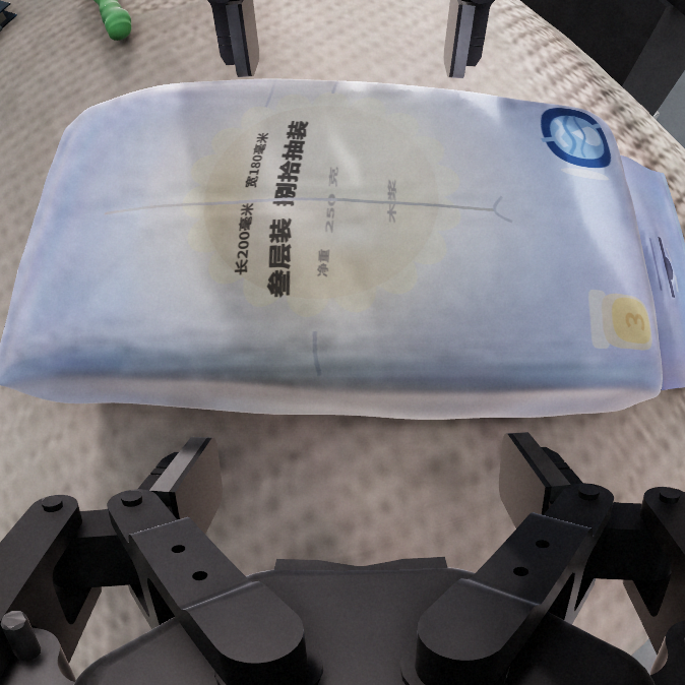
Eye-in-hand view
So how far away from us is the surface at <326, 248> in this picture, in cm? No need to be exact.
Approximately 14 cm
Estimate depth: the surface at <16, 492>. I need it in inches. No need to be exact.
Approximately 7 in
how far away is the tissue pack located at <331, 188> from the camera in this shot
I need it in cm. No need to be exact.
Approximately 14 cm
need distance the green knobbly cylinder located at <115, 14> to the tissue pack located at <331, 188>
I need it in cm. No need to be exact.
Approximately 23 cm
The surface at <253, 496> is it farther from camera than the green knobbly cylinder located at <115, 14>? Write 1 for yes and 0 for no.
0
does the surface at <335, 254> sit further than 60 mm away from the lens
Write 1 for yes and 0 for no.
1
